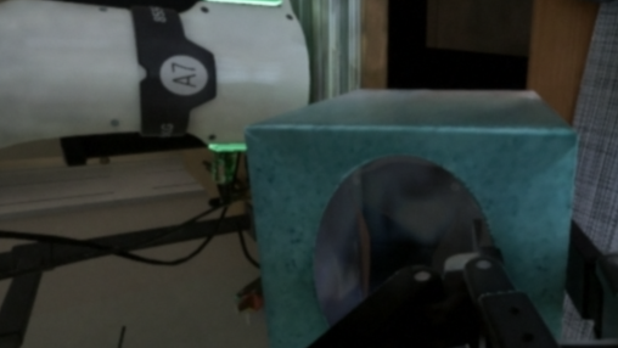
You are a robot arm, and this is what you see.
Determine whether the spot at pixel x=66, y=66 is positioned at a distance of less than 60 cm from the camera. Answer yes or no. Yes.
How far back from the lens is the spot at pixel x=6, y=335? Roughly 54.1 cm.
Say how much deeper the spot at pixel x=208, y=265 sits than the spot at pixel x=359, y=51. Roughly 107.9 cm.
Estimate how far from the lens the spot at pixel x=163, y=287 is. Roughly 137.9 cm.
depth of the spot at pixel x=145, y=253 Roughly 162.9 cm.
Distance of the spot at pixel x=11, y=292 from the lens? Roughly 62.9 cm.
Tell me how far it is between the spot at pixel x=66, y=66 and the spot at pixel x=208, y=265. Roughly 119.6 cm.
